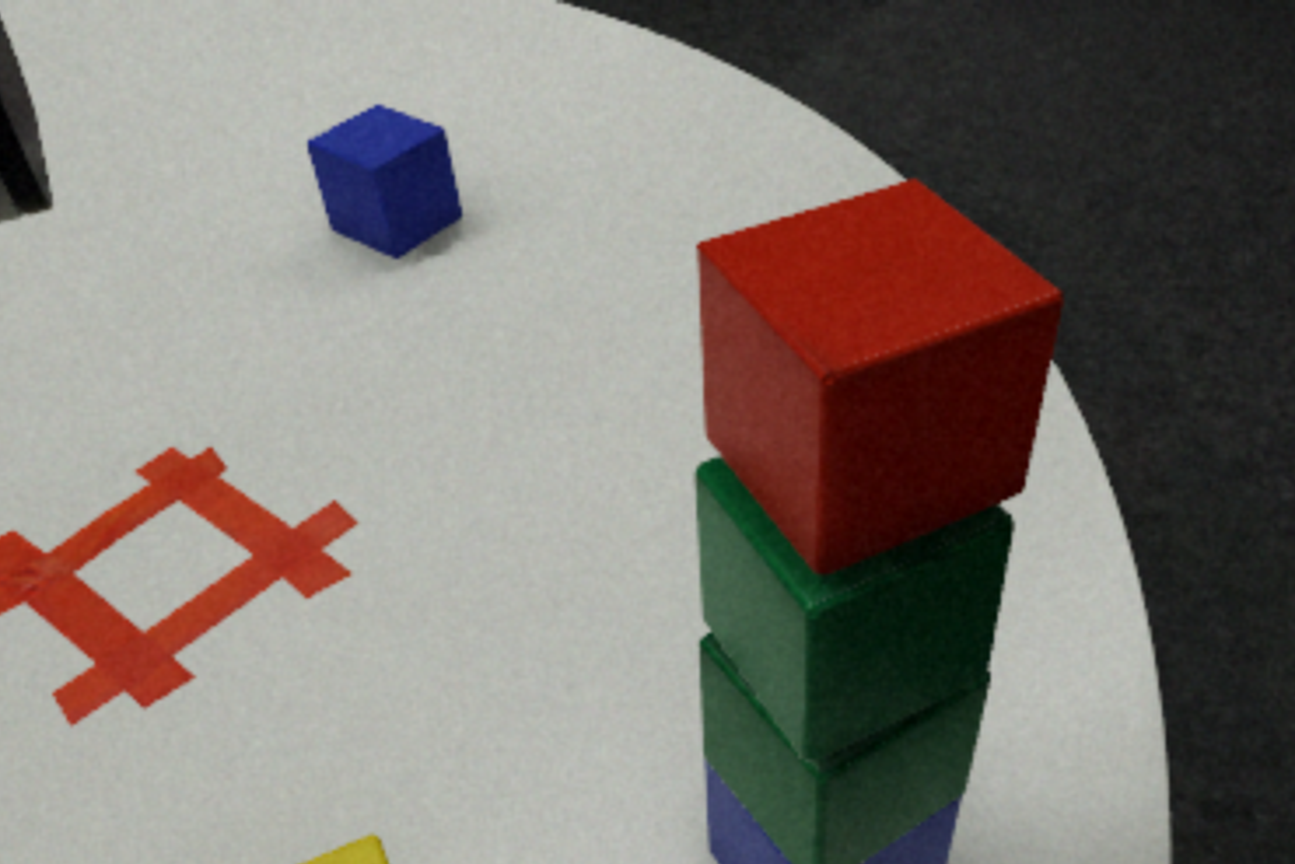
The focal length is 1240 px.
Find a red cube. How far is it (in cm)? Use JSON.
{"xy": [932, 320], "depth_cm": 21.3}
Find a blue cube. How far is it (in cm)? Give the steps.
Pixel: (372, 155)
Endpoints: (367, 109), (408, 251)
Size in pixels = sqrt((408 - 367)**2 + (251 - 109)**2) = 148 px
Real size ~ 7.3 cm
Depth = focal length * real size / size in pixels = 1240 * 7.3 / 148 = 61.2 cm
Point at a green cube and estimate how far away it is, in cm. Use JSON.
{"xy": [925, 610], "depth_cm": 25.0}
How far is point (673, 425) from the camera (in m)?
0.51
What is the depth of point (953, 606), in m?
0.26
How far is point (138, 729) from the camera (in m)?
0.40
